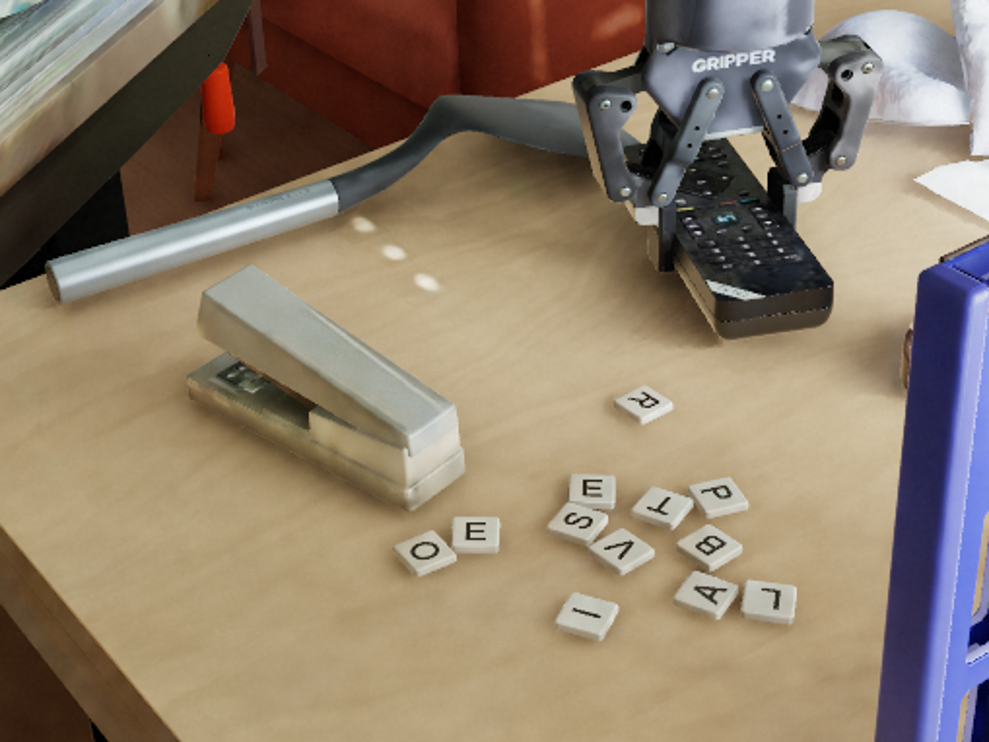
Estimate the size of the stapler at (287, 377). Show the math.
Physical size ≈ 13.5 cm
Edges: (198, 315), (445, 487)
Size in pixels = √((445 − 198)² + (487 − 315)²) = 301 px
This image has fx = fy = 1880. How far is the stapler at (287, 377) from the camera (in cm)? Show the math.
Depth = focal length × physical size / size in pixels = 1880 × 13.5 / 301 = 84.3 cm
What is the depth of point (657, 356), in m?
0.86
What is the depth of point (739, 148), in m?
1.02
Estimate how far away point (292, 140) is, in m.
2.72
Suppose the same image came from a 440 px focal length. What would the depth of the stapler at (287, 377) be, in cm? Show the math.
Depth = focal length × physical size / size in pixels = 440 × 13.5 / 301 = 19.7 cm
